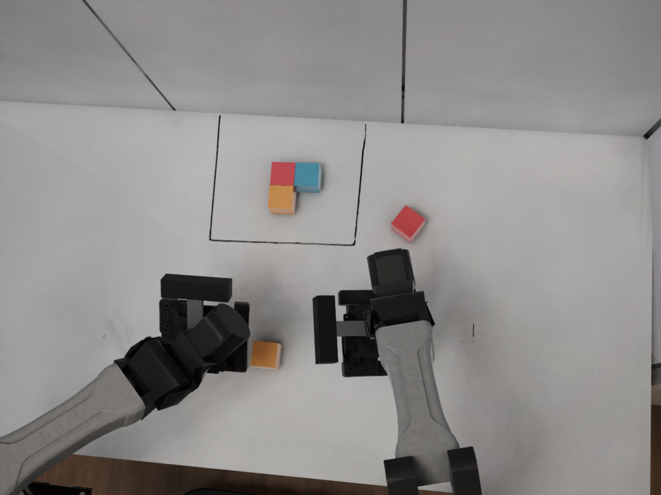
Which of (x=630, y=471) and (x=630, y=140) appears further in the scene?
(x=630, y=140)

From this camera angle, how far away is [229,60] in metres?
1.155

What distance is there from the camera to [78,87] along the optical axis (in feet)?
4.365

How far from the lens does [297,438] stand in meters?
1.268

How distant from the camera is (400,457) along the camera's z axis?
79.2 cm

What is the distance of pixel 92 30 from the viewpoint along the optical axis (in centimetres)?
108.7

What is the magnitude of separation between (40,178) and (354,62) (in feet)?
2.060

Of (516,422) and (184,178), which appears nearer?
(516,422)

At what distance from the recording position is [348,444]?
1259mm

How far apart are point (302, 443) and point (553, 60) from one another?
0.689 metres

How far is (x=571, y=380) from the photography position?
125.1 centimetres

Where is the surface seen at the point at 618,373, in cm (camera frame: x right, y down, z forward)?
(45.2, 19.8, 124.7)

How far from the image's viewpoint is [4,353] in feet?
4.387

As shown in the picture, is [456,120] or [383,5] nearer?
[383,5]

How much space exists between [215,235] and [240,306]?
27.6 cm

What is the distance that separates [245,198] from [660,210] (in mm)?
672

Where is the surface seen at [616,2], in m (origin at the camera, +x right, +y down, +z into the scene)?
(0.319, -0.273, 0.886)
